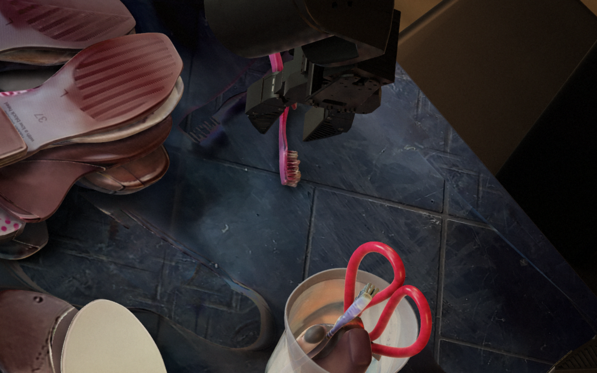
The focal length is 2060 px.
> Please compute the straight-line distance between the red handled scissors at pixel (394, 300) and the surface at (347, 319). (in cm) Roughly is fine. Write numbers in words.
four centimetres
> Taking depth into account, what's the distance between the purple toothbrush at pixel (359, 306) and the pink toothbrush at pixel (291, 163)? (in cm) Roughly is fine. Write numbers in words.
twenty-seven centimetres
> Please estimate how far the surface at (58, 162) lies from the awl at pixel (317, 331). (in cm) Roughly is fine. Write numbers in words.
twenty-nine centimetres
